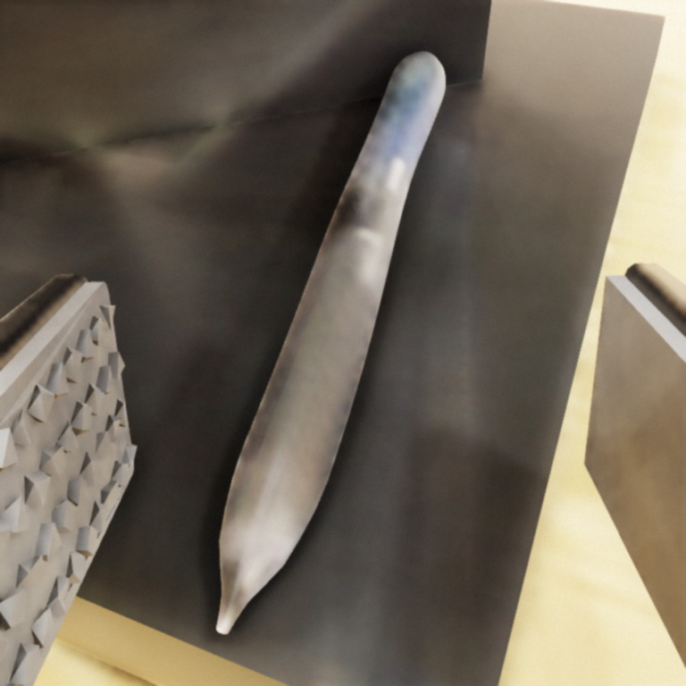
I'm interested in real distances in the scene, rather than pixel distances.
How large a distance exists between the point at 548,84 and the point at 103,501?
16.1cm

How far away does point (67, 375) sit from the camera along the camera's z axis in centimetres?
7.4

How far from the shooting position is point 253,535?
89mm

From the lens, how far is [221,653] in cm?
8.8

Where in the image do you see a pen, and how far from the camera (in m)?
[263, 520], 0.090 m

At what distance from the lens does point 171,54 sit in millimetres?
168

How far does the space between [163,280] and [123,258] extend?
0.035 feet

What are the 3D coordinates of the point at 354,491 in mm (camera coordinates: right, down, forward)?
(1, 20, 104)

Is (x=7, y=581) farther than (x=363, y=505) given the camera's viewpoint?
No

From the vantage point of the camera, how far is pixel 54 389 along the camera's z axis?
70 millimetres

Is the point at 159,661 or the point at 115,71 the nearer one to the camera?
the point at 159,661

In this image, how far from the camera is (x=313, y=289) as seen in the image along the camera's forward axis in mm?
117

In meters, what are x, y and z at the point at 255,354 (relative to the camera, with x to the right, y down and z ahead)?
(-0.014, 0.002, 0.124)

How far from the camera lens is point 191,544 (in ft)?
0.322

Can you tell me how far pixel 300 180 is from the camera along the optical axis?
16.4 centimetres

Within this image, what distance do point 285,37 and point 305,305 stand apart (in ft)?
0.287

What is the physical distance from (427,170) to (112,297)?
0.072 meters

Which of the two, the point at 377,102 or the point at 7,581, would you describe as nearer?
the point at 7,581
